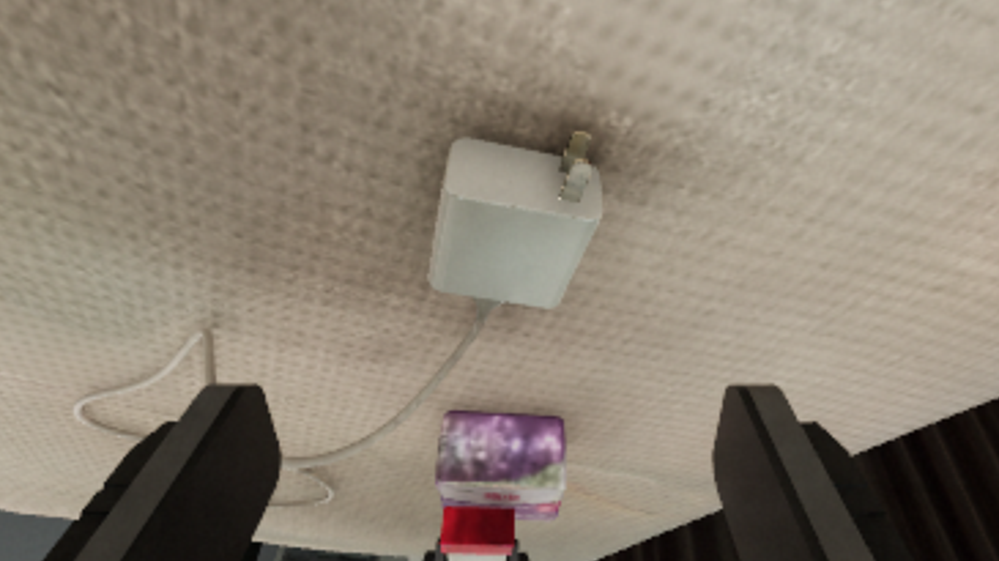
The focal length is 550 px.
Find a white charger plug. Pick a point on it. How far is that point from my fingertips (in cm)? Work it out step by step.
Where the fingertips would meet: at (495, 416), depth ≈ 9.2 cm
White charger plug: at (513, 247), depth ≈ 17.7 cm
Ahead = object depth - fingertip depth = 17.7 - 9.2 = 8.5 cm
Right of the fingertips ≈ -0.1 cm
Down from the fingertips ≈ -2.1 cm
Distance = √(ahead² + right² + down²) = √(8.5² + (-0.1)² + (-2.1)²) = 8.8 cm
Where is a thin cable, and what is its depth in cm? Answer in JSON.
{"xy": [433, 381], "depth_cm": 23.7}
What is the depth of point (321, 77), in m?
0.166
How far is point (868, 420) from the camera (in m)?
0.331
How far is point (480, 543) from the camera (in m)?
0.288
